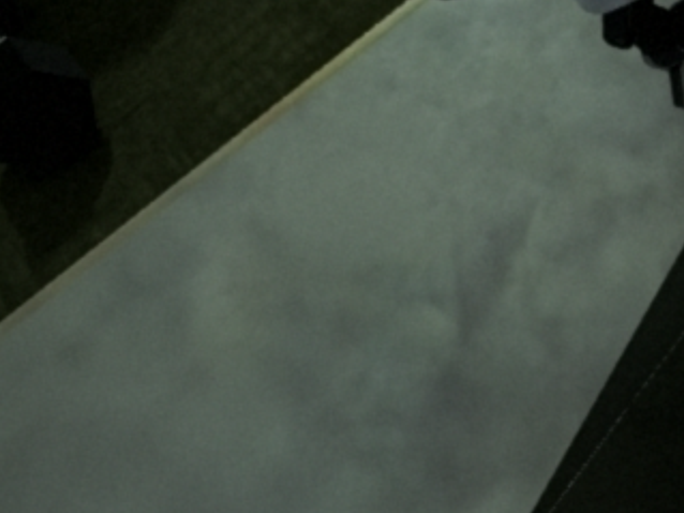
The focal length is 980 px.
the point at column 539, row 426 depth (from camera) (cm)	46
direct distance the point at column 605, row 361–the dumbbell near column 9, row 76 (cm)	88
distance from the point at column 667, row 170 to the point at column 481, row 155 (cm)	10
